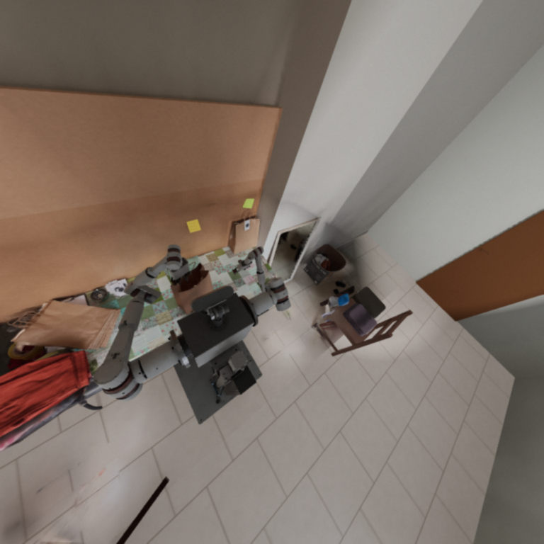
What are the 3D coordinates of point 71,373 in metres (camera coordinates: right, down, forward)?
(-0.979, 0.495, 0.931)

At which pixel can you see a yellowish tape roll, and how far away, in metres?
[16,353], 0.995 metres

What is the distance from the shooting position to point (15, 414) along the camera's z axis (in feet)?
2.65

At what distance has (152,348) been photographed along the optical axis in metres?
1.20

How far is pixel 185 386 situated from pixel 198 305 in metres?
1.17

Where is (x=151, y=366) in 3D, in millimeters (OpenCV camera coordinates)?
(-441, 348, 702)

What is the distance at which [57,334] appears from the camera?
1.06 meters

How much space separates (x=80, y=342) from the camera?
3.483ft

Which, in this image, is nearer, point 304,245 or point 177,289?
point 177,289

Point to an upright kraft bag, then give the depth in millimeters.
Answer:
(248, 237), 1696 millimeters

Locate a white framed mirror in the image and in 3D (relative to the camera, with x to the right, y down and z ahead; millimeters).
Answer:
(297, 235), at (251, -365, 1909)

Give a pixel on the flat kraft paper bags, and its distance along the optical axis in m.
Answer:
[71,316], 1.126 m

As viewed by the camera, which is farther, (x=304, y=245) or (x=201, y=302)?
(x=304, y=245)

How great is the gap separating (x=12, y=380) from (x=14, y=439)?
240mm

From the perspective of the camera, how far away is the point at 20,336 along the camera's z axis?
3.335 feet

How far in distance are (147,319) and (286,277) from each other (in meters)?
1.68

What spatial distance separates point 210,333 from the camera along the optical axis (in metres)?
0.77

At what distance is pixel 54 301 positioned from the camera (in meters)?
1.15

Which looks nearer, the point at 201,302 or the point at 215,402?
the point at 201,302

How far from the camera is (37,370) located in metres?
0.91

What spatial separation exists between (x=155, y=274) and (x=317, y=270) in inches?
83.94
